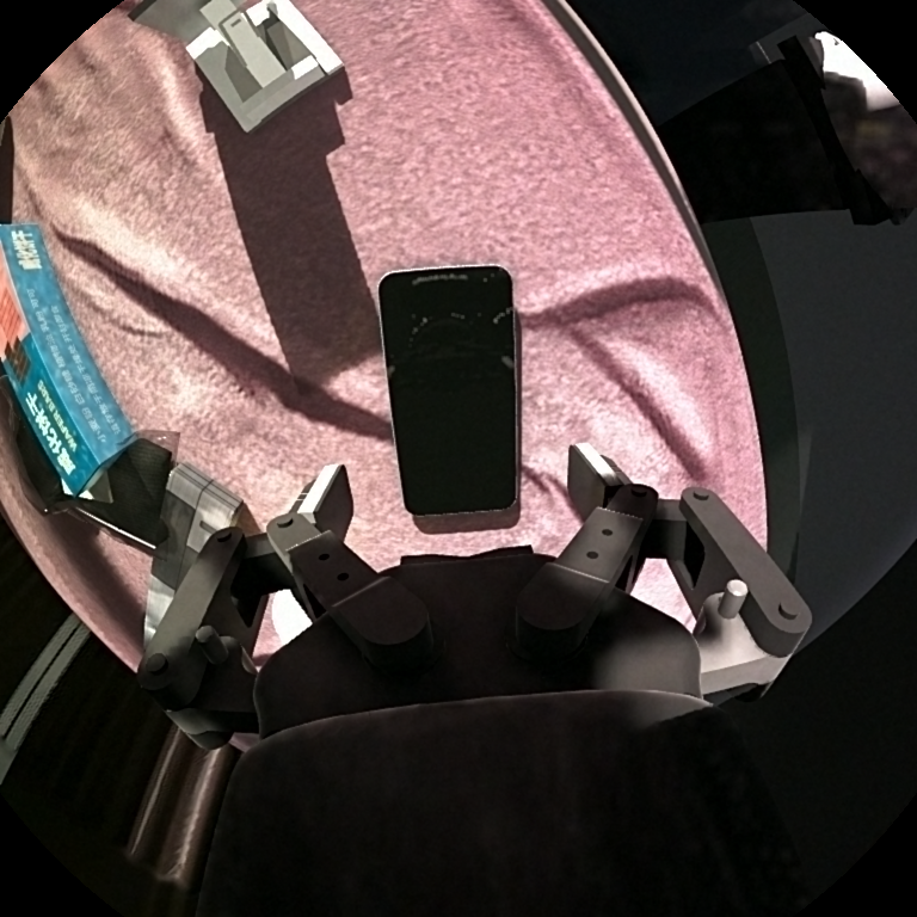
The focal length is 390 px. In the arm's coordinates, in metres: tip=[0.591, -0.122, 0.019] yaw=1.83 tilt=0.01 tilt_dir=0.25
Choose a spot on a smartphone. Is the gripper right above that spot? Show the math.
Smartphone: pixel (477, 387)
Going straight down, the gripper lands at: (453, 415)
Gap right in the image ≈ 0.014 m
Gap up in the image ≈ 0.015 m
Image right, in the arm's axes = (cos(yaw), sin(yaw)) = (cos(1.83), sin(1.83)) = (-0.256, 0.967)
Image up, in the arm's axes = (-sin(yaw), cos(yaw)) = (-0.967, -0.256)
Move = gap right × image right + gap up × image up = 0.014 × (-0.256, 0.967) + 0.015 × (-0.967, -0.256) = (-0.018, 0.010) m
New position = tip + move = (0.591, -0.122) + (-0.018, 0.010) = (0.573, -0.112) m
Length of the move = √((-0.018)² + 0.010²) = 0.021 m
Lined up (within 0.02 m)? 0.021 ≥ 0.02, so no
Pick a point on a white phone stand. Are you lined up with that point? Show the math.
White phone stand: pixel (262, 74)
Going straight down, the gripper lands at: (453, 415)
Gap right in the image ≈ -0.087 m
Gap up in the image ≈ 0.215 m
Image right, in the arm's axes = (cos(yaw), sin(yaw)) = (cos(1.83), sin(1.83)) = (-0.256, 0.967)
Image up, in the arm's axes = (-sin(yaw), cos(yaw)) = (-0.967, -0.256)
Move = gap right × image right + gap up × image up = -0.087 × (-0.256, 0.967) + 0.215 × (-0.967, -0.256) = (-0.186, -0.139) m
New position = tip + move = (0.591, -0.122) + (-0.186, -0.139) = (0.405, -0.261) m
Length of the move = √((-0.186)² + (-0.139)²) = 0.232 m
Lined up (within 0.02 m)? 0.232 ≥ 0.02, so no
